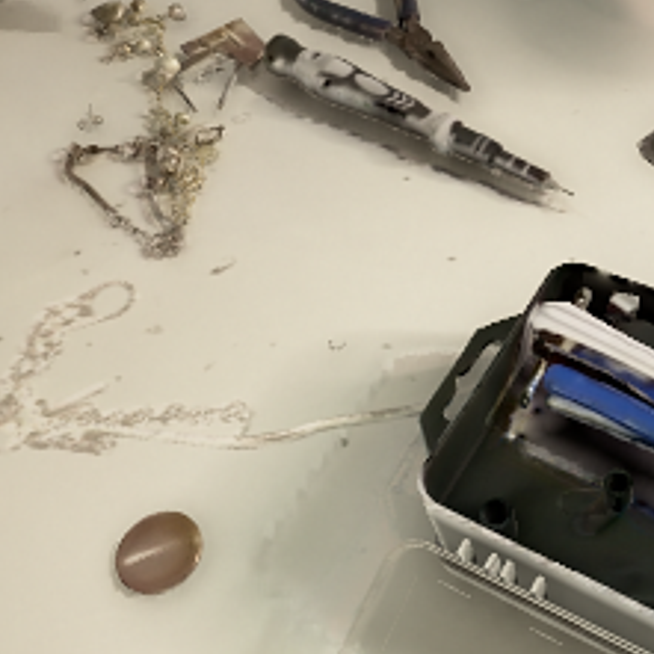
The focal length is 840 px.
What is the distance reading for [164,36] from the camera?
0.449 metres

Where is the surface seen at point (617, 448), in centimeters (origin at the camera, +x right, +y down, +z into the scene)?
(8.2, 3.4, 22.9)

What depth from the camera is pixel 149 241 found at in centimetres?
36.5

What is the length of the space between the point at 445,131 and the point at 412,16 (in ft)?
0.286

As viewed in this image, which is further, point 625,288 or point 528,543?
point 625,288

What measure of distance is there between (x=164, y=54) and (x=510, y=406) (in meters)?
0.261

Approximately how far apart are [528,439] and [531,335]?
3.2cm

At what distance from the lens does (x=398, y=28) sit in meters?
0.398

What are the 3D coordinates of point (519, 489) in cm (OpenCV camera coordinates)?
(5.4, 4.6, 23.0)

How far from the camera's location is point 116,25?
0.456 metres

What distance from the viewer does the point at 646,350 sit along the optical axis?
0.731 ft

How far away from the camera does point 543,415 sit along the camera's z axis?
241 mm

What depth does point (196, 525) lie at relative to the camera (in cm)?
28.0

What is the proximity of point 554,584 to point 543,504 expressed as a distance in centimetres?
2.6

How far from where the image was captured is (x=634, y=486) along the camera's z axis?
22.1 cm

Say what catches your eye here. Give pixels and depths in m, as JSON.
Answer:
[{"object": "charm bracelet", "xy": [173, 164], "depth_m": 0.383}]
